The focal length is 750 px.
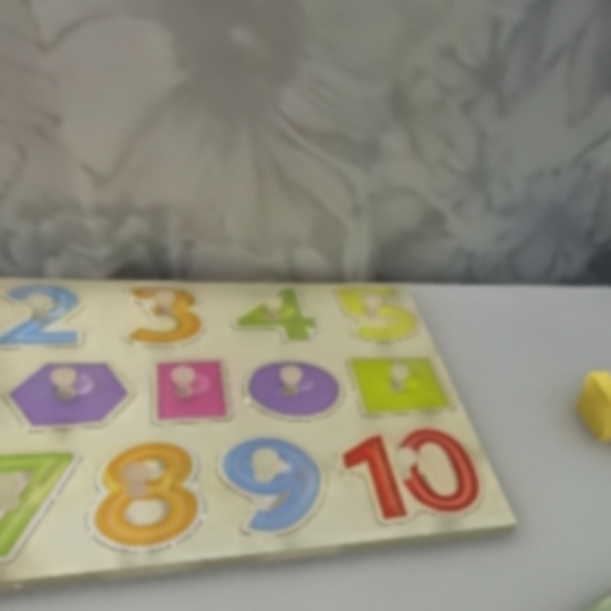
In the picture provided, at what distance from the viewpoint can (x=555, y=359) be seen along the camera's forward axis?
1.511 feet

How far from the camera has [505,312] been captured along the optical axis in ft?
1.660

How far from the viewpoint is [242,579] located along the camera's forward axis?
30.4 centimetres

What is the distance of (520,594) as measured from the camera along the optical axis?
0.301 m

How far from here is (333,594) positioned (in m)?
0.299

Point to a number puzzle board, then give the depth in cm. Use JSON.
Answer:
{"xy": [170, 377], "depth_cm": 38.2}

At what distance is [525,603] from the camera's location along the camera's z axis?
0.297 metres

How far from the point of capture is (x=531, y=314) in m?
0.507

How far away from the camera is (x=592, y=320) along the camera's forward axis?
19.96 inches
